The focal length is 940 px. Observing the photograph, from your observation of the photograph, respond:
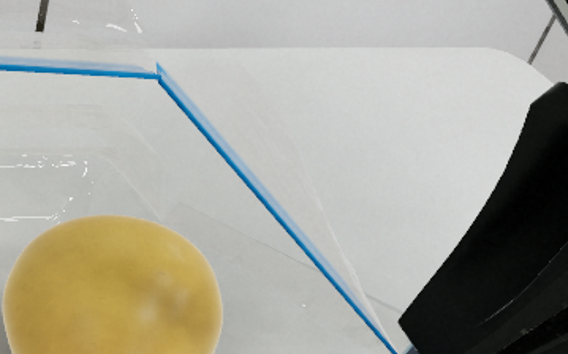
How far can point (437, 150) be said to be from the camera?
570 millimetres

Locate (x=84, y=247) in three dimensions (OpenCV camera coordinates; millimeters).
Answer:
(-63, 22, 292)

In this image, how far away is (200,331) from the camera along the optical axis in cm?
29.8

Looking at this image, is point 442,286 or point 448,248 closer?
point 442,286

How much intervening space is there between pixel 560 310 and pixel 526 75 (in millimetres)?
489

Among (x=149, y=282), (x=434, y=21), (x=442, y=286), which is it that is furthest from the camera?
(x=434, y=21)

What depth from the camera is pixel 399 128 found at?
1.894 ft

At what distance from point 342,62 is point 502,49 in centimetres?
17.2

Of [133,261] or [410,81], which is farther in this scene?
[410,81]

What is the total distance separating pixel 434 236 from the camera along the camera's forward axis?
49.5cm

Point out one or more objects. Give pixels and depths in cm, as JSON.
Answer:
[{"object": "yellow pear", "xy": [143, 286], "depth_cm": 28.7}]

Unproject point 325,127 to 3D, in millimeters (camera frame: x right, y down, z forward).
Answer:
(23, -28, 551)

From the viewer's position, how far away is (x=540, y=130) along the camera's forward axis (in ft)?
0.808

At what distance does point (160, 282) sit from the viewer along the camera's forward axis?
29.0 cm

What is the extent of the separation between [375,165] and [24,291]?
0.278 m

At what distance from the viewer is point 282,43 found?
24.42 inches

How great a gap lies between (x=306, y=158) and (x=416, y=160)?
73mm

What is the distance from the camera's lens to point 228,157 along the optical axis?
20.1cm
